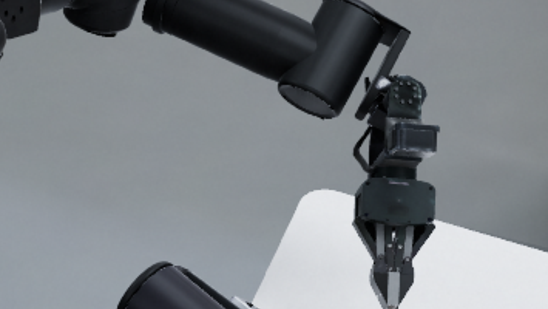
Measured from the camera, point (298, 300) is 3.6m away.
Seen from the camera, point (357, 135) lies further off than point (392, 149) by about 1.8m.
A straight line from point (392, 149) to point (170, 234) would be 1.6m long.
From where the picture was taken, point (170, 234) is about 4.9m away.
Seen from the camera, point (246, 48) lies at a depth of 3.4m.
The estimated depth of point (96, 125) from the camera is 5.0m.
